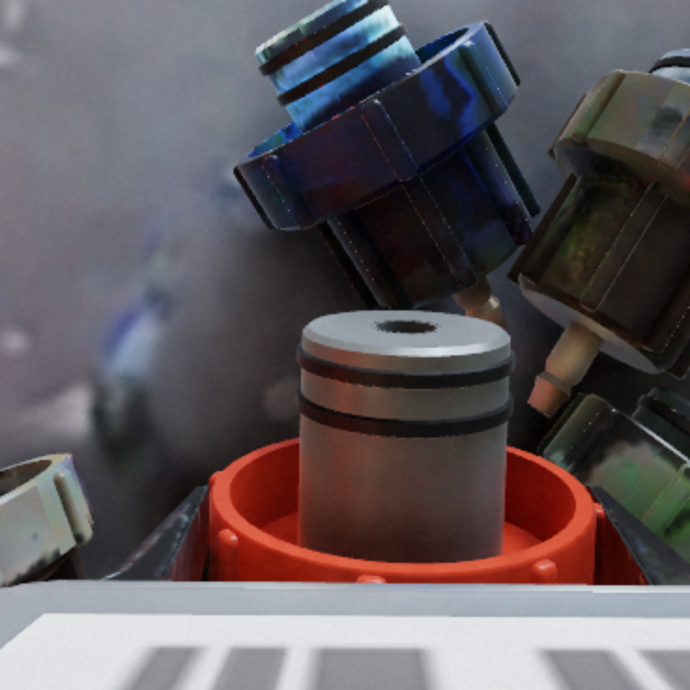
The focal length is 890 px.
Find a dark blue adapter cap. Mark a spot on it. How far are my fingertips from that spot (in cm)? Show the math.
Where the fingertips would meet: at (398, 491), depth ~ 15.3 cm
Dark blue adapter cap: at (442, 191), depth ~ 17.2 cm
Ahead = object depth - fingertip depth = 17.2 - 15.3 = 1.9 cm
Right of the fingertips ~ 0.9 cm
Down from the fingertips ~ -5.2 cm
Distance = sqrt(ahead**2 + right**2 + down**2) = sqrt(1.9**2 + 0.9**2 + (-5.2)**2) = 5.6 cm
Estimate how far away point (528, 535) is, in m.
0.157
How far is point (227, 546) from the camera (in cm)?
12.4
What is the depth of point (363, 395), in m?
0.128
